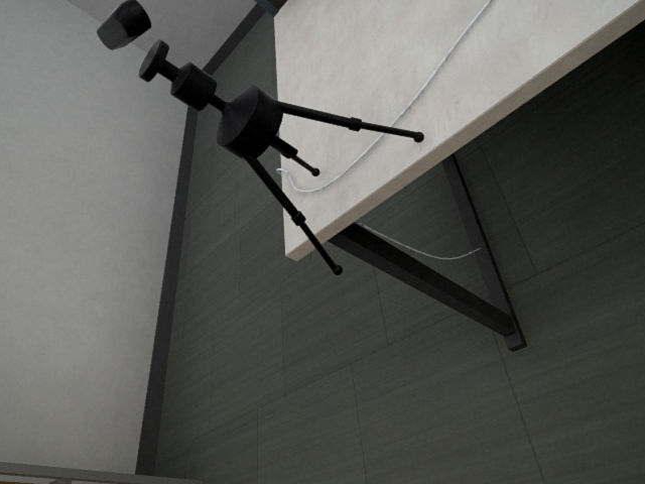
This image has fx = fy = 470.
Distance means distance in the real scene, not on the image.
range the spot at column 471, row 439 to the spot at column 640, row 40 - 3.7 ft
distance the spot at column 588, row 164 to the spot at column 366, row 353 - 2.8 ft
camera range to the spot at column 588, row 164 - 4.1 ft
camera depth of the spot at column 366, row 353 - 5.0 ft
